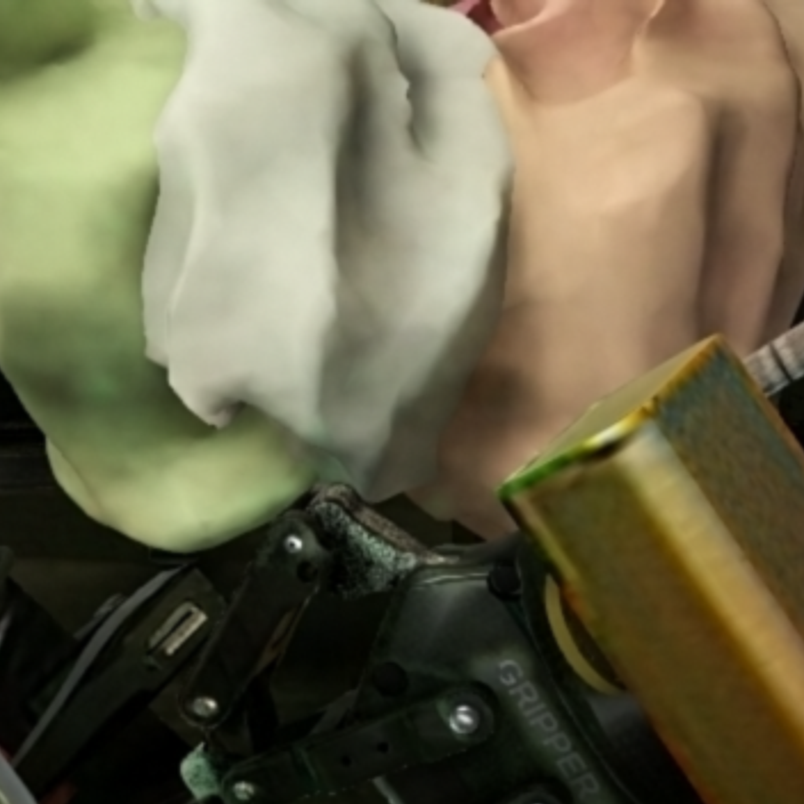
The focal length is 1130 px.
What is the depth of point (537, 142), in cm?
31.5
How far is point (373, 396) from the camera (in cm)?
29.9
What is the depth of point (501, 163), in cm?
31.3
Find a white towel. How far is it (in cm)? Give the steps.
Location: (323, 195)
Edge pixels: (146, 251), (507, 251)
Size in the image = 507 − 146 = 361 px
Real size ≈ 9.8 cm
Depth = focal length × real size / size in the image = 1130 × 9.8 / 361 = 30.7 cm
